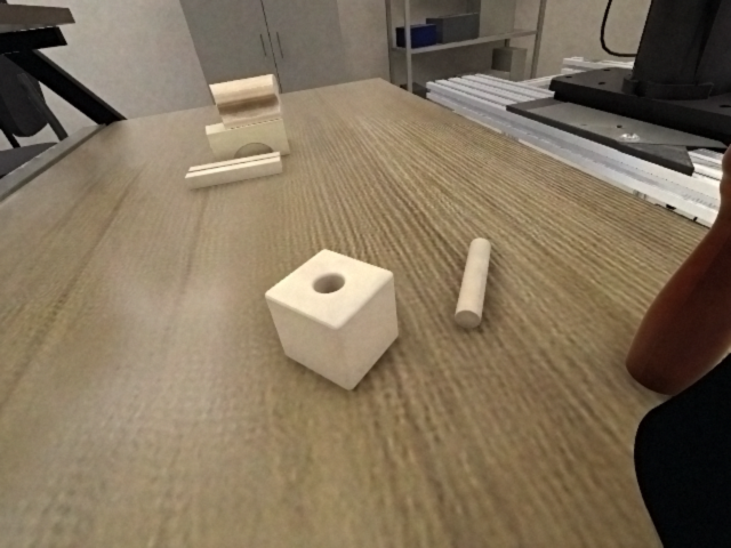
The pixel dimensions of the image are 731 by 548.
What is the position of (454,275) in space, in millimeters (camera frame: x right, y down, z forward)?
(37, 1, 156)

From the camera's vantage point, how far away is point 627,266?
0.15 metres

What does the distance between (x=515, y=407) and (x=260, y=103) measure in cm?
28.7

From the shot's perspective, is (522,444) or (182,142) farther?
(182,142)

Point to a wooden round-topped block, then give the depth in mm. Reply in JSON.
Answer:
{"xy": [227, 97], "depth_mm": 278}

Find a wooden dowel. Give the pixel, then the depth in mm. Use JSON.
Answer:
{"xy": [467, 308], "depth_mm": 126}

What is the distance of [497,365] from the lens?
0.12 metres

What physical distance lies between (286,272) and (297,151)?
0.18m

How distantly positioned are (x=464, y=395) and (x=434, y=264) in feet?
0.22

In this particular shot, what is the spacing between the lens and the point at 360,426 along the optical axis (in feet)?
0.34

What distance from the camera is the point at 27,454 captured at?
0.360ft

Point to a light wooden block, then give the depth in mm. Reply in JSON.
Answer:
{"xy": [345, 324], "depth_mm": 100}

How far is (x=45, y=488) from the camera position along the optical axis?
101 millimetres

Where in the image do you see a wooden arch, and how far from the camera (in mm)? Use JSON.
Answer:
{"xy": [229, 143], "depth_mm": 293}

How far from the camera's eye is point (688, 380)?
3.79 inches

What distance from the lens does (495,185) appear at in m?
0.22

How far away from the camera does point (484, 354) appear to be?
0.396 feet

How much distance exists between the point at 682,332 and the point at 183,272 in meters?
0.19

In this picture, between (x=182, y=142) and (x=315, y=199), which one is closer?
(x=315, y=199)

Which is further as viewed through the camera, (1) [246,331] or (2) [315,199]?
(2) [315,199]

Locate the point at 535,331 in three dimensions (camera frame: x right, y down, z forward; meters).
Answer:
(0.058, 0.020, 0.126)
